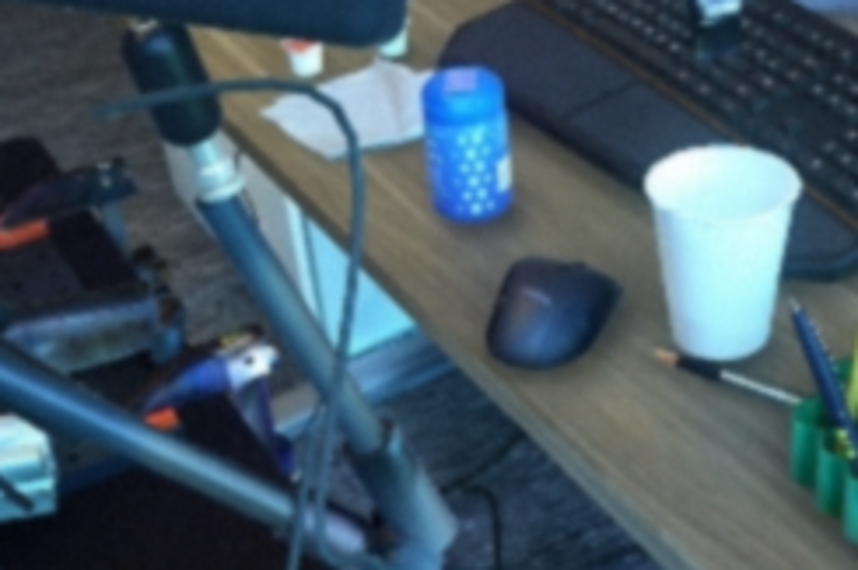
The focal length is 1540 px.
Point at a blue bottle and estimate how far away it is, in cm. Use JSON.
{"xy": [481, 138], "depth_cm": 105.0}
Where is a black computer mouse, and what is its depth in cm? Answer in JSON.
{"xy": [555, 298], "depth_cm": 93.9}
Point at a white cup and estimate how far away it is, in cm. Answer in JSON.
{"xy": [719, 232], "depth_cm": 86.8}
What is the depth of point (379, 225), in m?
1.100
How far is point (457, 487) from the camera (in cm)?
198.9
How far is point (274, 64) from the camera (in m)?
1.345
